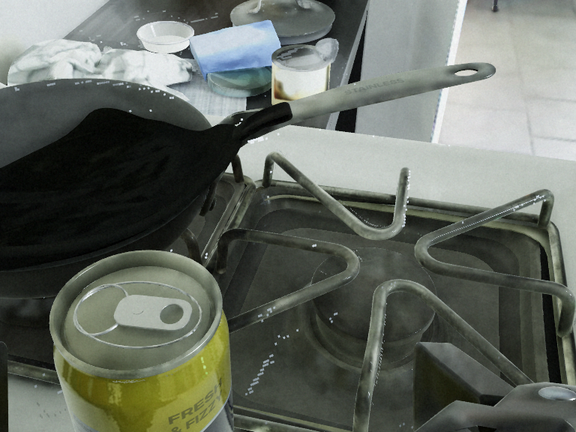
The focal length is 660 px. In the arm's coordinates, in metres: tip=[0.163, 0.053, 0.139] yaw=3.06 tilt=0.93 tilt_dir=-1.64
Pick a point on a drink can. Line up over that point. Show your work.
Drink can: pixel (112, 348)
Going straight down, the gripper lands: below the picture
Error right in the picture ≈ -0.035 m
Error up in the picture ≈ 0.044 m
Picture right, in the arm's axes = (cos(yaw), sin(yaw)) = (cos(3.06), sin(3.06)) = (-0.997, 0.082)
Picture up, in the arm's axes = (-sin(yaw), cos(yaw)) = (-0.082, -0.997)
Move = error right × picture right + error up × picture up = -0.035 × (-0.997, 0.082) + 0.044 × (-0.082, -0.997) = (0.031, -0.047) m
Goal = tip + move = (0.163, 0.053) + (0.031, -0.047) = (0.194, 0.006) m
Distance to move = √(0.031² + (-0.047)²) = 0.056 m
Lined up before moving (within 0.02 m)? 0.056 ≥ 0.02, so no
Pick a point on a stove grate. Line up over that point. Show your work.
Stove grate: pixel (574, 370)
Going straight down, the gripper lands: below the picture
Error right in the picture ≈ 0.181 m
Error up in the picture ≈ 0.146 m
Picture right, in the arm's axes = (cos(yaw), sin(yaw)) = (cos(3.06), sin(3.06)) = (-0.997, 0.082)
Picture up, in the arm's axes = (-sin(yaw), cos(yaw)) = (-0.082, -0.997)
Move = error right × picture right + error up × picture up = 0.181 × (-0.997, 0.082) + 0.146 × (-0.082, -0.997) = (-0.192, -0.131) m
Goal = tip + move = (0.163, 0.053) + (-0.192, -0.131) = (-0.029, -0.078) m
Distance to move = √((-0.192)² + (-0.131)²) = 0.232 m
Lined up before moving (within 0.02 m)? 0.232 ≥ 0.02, so no
